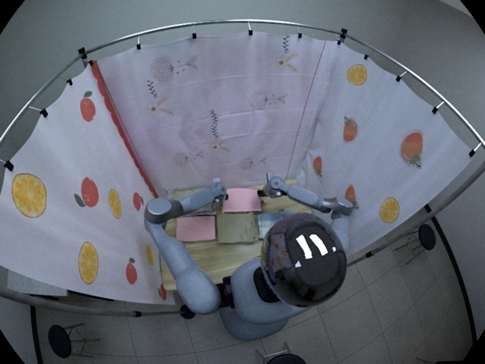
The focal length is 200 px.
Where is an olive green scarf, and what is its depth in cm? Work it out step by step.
Position in the image: (242, 224)
Opposite edges: (216, 228), (258, 227)
Size in pixels = sqrt((258 - 216)**2 + (228 - 227)**2) = 42 px
Physical size ~ 25.6 cm
Depth = focal length * physical size / size in pixels = 200 * 25.6 / 42 = 121.9 cm
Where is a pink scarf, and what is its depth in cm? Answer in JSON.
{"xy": [204, 232], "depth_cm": 113.8}
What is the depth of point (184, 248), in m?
0.59
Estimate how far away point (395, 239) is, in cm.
63.6
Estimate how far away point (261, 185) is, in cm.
139.1
